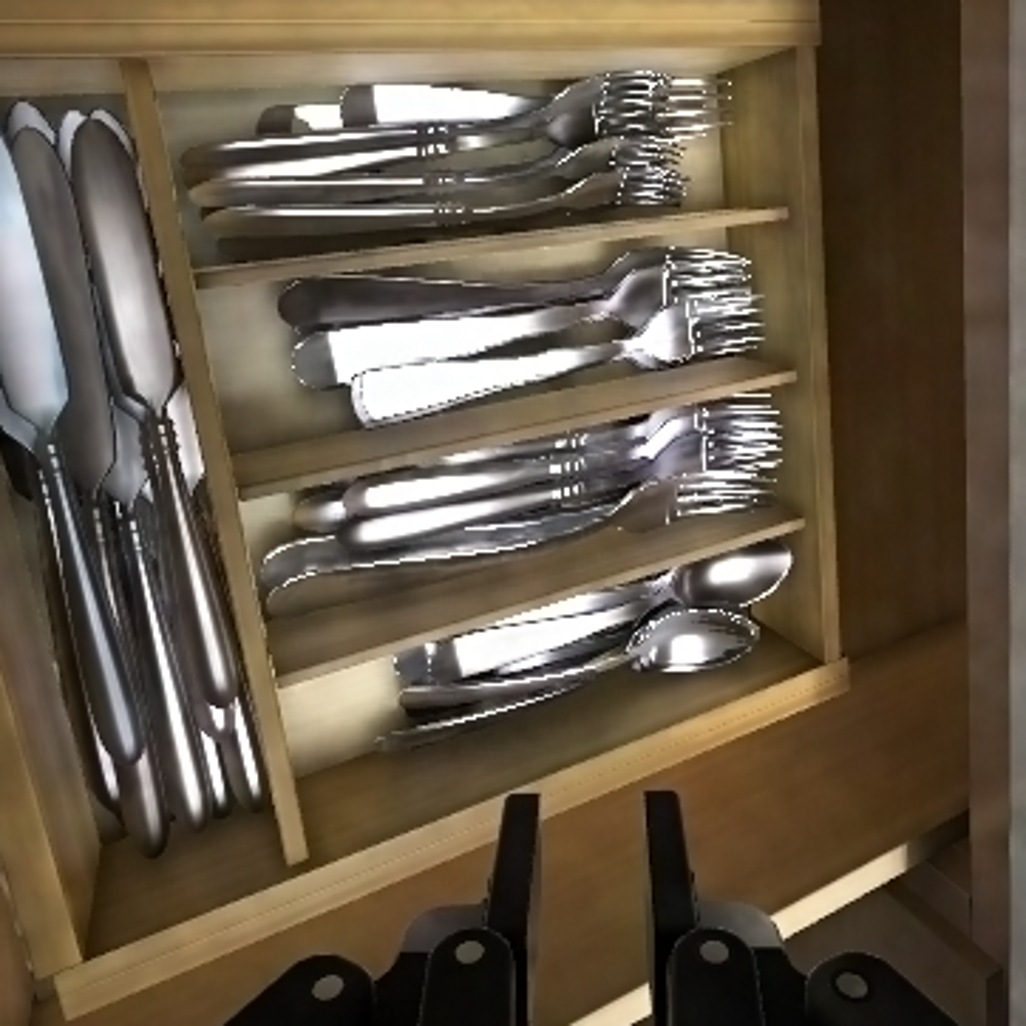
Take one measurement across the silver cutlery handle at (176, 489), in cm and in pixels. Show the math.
True size ≈ 19.9 cm
Edge pixels: (90, 119), (228, 707)
Apparent size = sqrt((228 - 90)^2 + (707 - 119)^2) = 604 px
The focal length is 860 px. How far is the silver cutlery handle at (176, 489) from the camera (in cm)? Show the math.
Distance from the camera = focal length * true size / apparent size = 860 * 19.9 / 604 = 28.3 cm
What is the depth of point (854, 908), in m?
0.405
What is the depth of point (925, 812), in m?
0.370
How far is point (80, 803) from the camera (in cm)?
29.8
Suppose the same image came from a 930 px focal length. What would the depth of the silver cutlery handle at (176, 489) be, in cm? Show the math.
Distance from the camera = focal length * true size / apparent size = 930 * 19.9 / 604 = 30.6 cm
